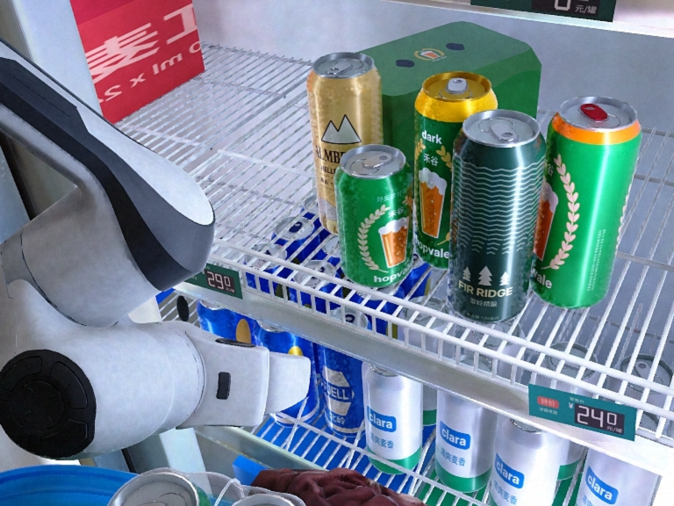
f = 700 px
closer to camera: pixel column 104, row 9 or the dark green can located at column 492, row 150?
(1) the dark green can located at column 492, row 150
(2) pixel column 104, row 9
1
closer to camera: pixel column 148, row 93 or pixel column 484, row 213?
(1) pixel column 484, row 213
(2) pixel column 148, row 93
1
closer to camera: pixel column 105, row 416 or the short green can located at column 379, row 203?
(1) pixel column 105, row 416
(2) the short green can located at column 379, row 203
1
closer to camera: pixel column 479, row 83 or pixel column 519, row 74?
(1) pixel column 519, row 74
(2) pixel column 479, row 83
2
